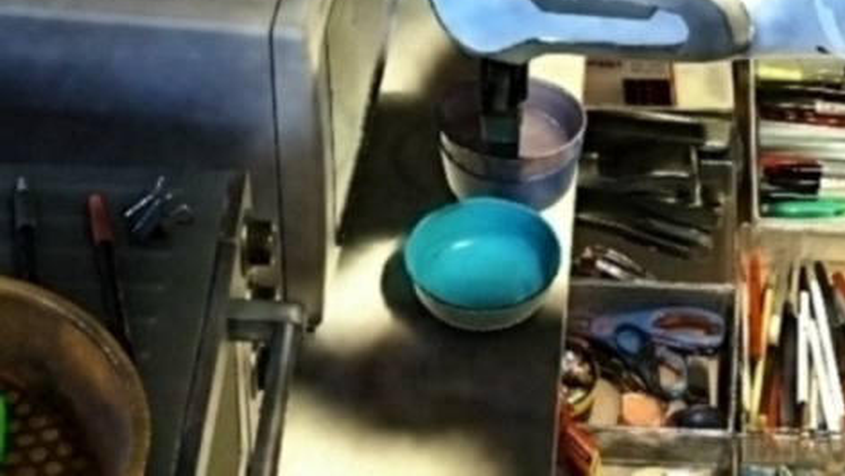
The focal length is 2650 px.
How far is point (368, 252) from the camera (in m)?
2.008
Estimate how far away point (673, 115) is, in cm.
234.1
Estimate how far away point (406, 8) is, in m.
2.229
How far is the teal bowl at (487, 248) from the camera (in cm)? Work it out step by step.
Actual size: about 11.5 cm
Opposite edges: (405, 263), (561, 263)
Apparent size = 561 - 405 = 156 px
Depth = focal length * actual size / apparent size = 2650 * 11.5 / 156 = 195.4 cm
